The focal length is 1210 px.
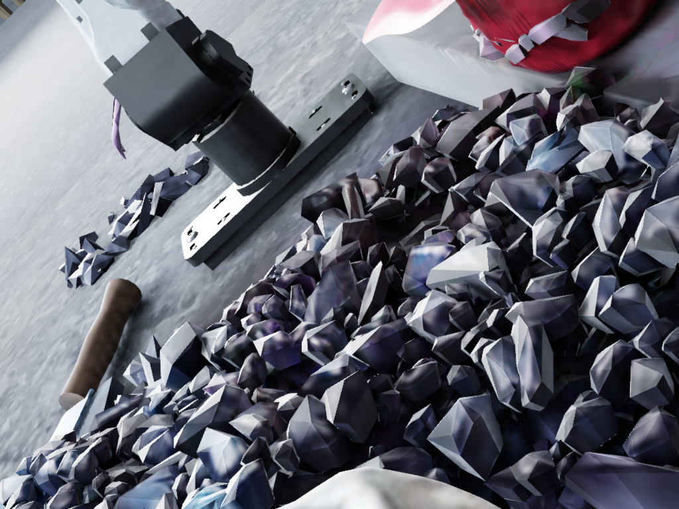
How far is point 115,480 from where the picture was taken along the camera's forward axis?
0.578 metres

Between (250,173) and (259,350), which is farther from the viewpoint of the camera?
(250,173)

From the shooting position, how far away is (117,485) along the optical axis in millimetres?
568

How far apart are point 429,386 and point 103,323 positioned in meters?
0.562

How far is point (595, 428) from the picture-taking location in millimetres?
413

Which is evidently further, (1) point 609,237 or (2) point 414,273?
(2) point 414,273

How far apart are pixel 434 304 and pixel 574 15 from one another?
0.581 feet

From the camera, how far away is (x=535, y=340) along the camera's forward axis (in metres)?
0.440

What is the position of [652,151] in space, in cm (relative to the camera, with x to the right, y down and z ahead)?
(12.1, -4.0, 47.0)

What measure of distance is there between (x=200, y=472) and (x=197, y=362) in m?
0.117

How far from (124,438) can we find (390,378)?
0.585 feet

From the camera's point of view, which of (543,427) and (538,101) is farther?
(538,101)

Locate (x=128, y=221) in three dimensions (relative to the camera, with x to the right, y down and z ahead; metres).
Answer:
(-0.212, -0.033, 1.218)

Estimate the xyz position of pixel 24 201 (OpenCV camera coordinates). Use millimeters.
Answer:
(-464, -78, 1785)

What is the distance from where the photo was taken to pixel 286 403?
20.45 inches

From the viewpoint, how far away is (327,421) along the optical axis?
0.469 metres

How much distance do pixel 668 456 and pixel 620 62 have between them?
0.834 feet

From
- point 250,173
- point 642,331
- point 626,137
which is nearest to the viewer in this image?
point 642,331

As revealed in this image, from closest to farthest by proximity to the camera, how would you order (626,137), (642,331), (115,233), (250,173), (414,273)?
1. (642,331)
2. (626,137)
3. (414,273)
4. (250,173)
5. (115,233)

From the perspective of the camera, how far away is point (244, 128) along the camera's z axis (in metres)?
0.941

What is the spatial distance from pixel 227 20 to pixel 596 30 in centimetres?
111.9

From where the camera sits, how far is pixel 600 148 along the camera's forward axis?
0.510 m

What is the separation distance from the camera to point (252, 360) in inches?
22.47
